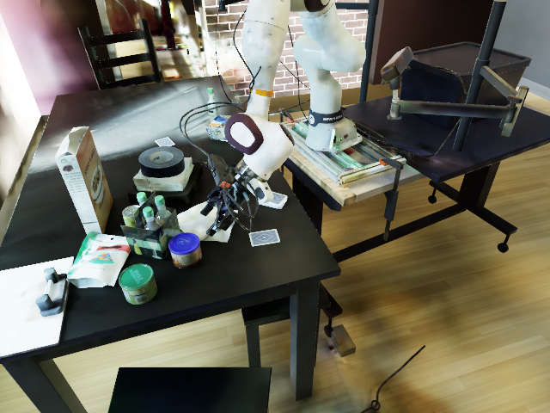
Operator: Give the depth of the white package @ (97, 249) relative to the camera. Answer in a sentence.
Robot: Relative to the camera, the white package @ (97, 249) sits at a depth of 115.6 cm.
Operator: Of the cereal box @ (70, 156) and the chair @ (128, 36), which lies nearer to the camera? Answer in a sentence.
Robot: Between the cereal box @ (70, 156) and the chair @ (128, 36), the one that comes first in depth is the cereal box.
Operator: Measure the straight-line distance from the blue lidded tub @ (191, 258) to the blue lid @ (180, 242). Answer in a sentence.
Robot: Taking depth into account, the blue lidded tub @ (191, 258) and the blue lid @ (180, 242) are 5.8 cm apart.
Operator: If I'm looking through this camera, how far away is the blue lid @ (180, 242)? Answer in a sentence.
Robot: Seen from the camera, the blue lid @ (180, 242) lies at a depth of 110.2 cm.
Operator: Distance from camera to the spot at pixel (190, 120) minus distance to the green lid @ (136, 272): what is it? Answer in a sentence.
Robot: Compared with the green lid @ (136, 272), the spot at pixel (190, 120) is farther from the lens by 90.3 cm.
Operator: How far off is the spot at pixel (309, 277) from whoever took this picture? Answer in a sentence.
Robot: The scene depth at the spot at pixel (309, 277) is 106.7 cm.
